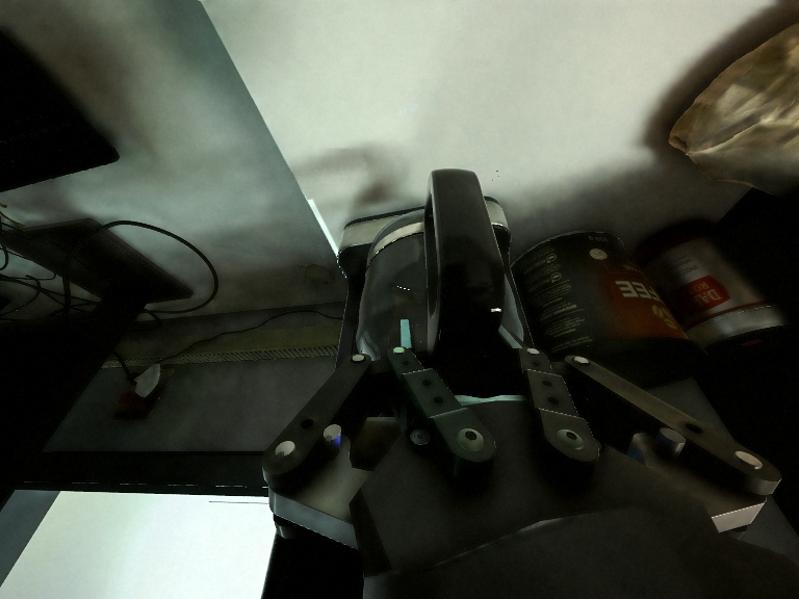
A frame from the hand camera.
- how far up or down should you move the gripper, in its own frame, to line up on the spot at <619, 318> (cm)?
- 2.7 cm down
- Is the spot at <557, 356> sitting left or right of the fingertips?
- Right
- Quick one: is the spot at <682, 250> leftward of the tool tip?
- No
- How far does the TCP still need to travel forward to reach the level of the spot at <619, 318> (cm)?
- 8.3 cm
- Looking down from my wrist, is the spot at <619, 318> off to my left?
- No
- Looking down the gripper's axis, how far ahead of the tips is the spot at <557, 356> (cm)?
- 8.5 cm
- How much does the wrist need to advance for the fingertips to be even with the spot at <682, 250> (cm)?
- 15.0 cm
